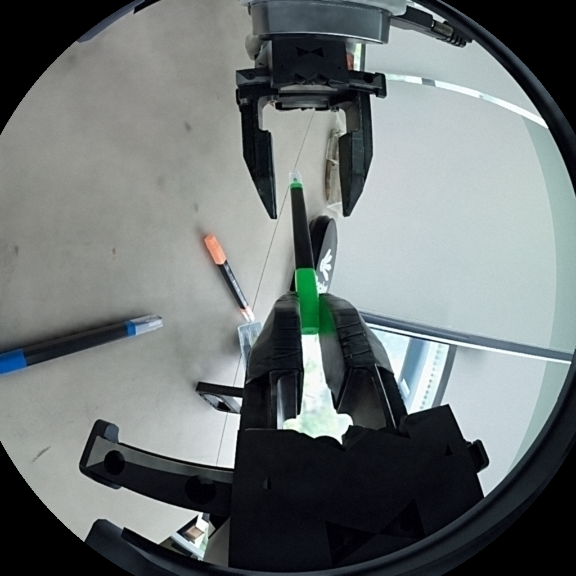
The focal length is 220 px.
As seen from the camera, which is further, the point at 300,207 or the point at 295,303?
the point at 300,207

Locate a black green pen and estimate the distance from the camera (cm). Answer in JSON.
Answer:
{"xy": [302, 252], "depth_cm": 11.9}

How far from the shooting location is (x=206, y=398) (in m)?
0.248

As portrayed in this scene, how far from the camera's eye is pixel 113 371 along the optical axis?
0.135 meters

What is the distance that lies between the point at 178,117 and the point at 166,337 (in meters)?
0.200

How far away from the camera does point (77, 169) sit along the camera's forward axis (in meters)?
0.081

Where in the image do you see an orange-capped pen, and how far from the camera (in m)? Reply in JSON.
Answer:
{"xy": [223, 262], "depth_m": 0.228}

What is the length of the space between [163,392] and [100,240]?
16.2 centimetres

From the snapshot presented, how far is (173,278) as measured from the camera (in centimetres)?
18.6

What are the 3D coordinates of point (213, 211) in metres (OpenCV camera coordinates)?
(-0.076, -0.078, 0.212)

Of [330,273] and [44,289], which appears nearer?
[44,289]

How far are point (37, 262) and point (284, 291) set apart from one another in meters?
0.391

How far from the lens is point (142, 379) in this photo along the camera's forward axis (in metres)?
0.165

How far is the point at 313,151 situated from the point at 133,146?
15.26 inches

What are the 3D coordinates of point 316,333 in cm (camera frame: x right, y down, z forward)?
(1.3, 2.0, 9.9)

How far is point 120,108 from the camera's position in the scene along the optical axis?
8.8 centimetres

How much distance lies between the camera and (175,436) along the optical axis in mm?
211

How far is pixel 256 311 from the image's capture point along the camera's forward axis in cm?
34.6

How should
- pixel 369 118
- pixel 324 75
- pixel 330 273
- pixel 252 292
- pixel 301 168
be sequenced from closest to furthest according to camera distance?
pixel 324 75
pixel 369 118
pixel 252 292
pixel 301 168
pixel 330 273

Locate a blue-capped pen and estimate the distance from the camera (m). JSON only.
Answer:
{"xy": [107, 336], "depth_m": 0.120}
